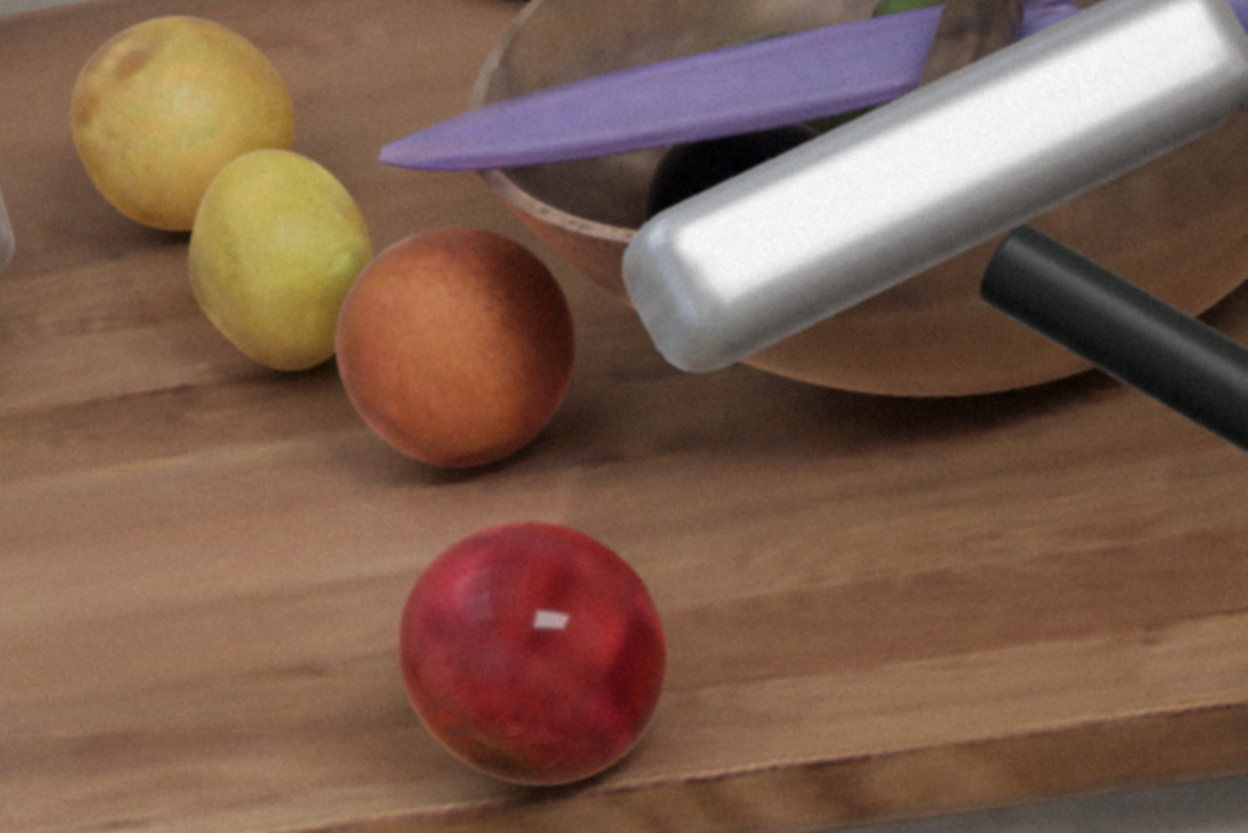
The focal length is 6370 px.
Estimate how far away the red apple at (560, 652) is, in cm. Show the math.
Physical size ≈ 7.8 cm
Edge pixels: (398, 652), (666, 652)
Size in pixels = 666 − 398 = 268 px
Distance = focal length × physical size / size in pixels = 6370 × 7.8 / 268 = 185.4 cm
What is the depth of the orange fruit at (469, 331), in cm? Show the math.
Physical size ≈ 7.8 cm
Edge pixels: (372, 429), (541, 260)
Size in pixels = √((541 − 372)² + (429 − 260)²) = 239 px
Distance = focal length × physical size / size in pixels = 6370 × 7.8 / 239 = 207.9 cm
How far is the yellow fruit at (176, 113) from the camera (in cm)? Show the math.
Physical size ≈ 7.6 cm
Edge pixels: (92, 179), (257, 50)
Size in pixels = √((257 − 92)² + (179 − 50)²) = 209 px
Distance = focal length × physical size / size in pixels = 6370 × 7.6 / 209 = 231.6 cm
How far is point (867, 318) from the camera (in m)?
1.932
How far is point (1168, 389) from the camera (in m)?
1.115
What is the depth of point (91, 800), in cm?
196.3
